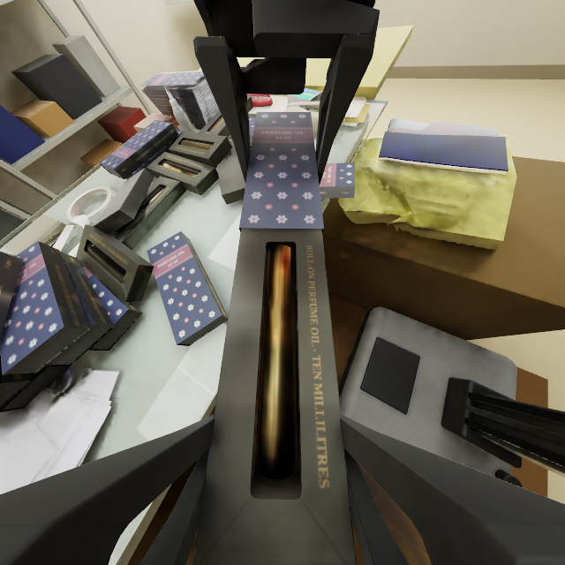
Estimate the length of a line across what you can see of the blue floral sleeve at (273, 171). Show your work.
Real size ≈ 5.9 cm
Endpoints: (248, 171), (317, 172)
Size in pixels = √((317 − 248)² + (172 − 171)²) = 69 px
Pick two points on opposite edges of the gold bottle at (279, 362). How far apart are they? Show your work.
Real size ≈ 1.8 cm
Endpoints: (262, 362), (295, 362)
Size in pixels = 295 − 262 = 33 px
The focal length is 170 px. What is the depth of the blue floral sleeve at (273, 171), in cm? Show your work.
Distance = focal length × real size ÷ size in pixels = 170 × 5.9 ÷ 69 = 14.5 cm
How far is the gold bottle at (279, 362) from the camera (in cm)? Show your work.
Distance = focal length × real size ÷ size in pixels = 170 × 1.8 ÷ 33 = 9.3 cm
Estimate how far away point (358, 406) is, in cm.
57.6
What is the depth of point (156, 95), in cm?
39.9
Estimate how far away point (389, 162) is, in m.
0.39
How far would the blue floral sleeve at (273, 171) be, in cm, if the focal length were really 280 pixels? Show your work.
Distance = focal length × real size ÷ size in pixels = 280 × 5.9 ÷ 69 = 23.9 cm
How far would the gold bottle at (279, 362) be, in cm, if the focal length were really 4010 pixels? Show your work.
Distance = focal length × real size ÷ size in pixels = 4010 × 1.8 ÷ 33 = 218.7 cm
